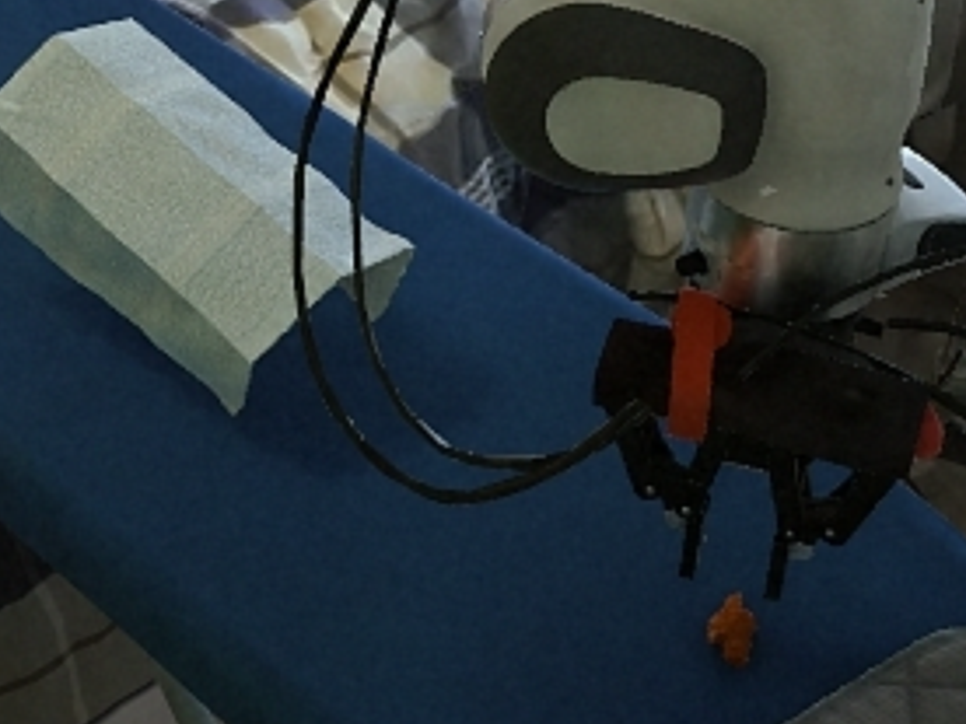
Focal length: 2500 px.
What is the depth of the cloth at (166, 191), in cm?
136.8
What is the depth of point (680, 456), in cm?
130.6
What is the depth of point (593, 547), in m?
1.250
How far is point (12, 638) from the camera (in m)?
1.766
